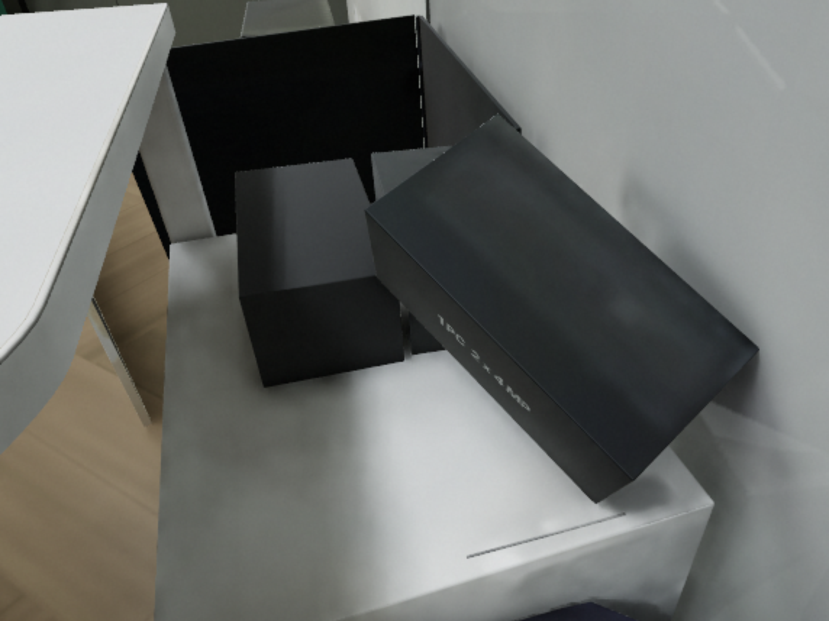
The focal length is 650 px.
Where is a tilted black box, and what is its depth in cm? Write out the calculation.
Pixel: (647, 340)
Endpoints: (420, 169), (682, 431)
Apparent size = sqrt((682 - 420)**2 + (431 - 169)**2) = 371 px
Real size ~ 19.6 cm
Distance = focal length * real size / apparent size = 650 * 19.6 / 371 = 34.3 cm
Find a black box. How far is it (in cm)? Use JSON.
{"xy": [329, 320], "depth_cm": 43.3}
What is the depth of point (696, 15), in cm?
33.5
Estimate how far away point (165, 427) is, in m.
0.422
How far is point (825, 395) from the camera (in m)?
0.287
